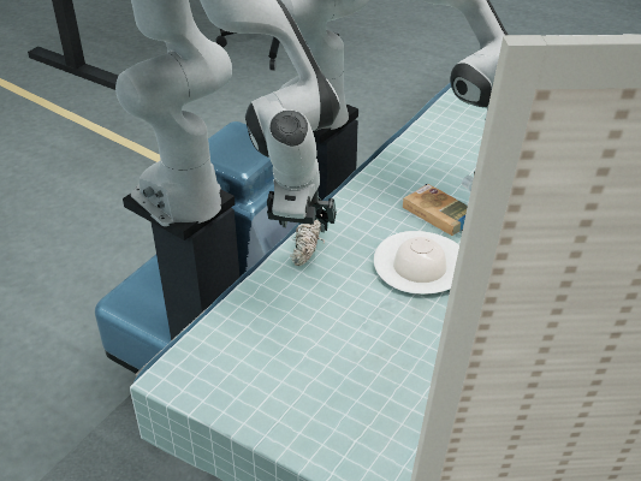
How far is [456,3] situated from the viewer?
174.0cm

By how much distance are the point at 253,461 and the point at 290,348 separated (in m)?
0.250

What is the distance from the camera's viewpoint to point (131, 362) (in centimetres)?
239.6

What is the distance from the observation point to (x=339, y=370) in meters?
1.586

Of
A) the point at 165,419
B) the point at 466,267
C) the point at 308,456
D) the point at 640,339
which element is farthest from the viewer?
the point at 165,419

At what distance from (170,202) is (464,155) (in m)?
0.770

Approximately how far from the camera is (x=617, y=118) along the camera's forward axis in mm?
605

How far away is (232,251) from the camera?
80.41 inches

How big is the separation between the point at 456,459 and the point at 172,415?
77.4cm

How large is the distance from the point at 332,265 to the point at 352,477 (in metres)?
0.542

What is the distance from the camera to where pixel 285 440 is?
1.461 m

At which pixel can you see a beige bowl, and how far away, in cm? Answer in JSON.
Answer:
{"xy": [413, 267], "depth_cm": 175.7}

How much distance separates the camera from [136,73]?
5.434ft

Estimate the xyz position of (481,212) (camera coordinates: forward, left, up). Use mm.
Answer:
(649, -126, 22)

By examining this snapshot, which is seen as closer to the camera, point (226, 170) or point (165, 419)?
point (165, 419)

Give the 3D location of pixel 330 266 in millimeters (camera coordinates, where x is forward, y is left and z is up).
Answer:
(1813, -21, -56)

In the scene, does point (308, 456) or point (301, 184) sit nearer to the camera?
point (308, 456)

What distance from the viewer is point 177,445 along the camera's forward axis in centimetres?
158.6
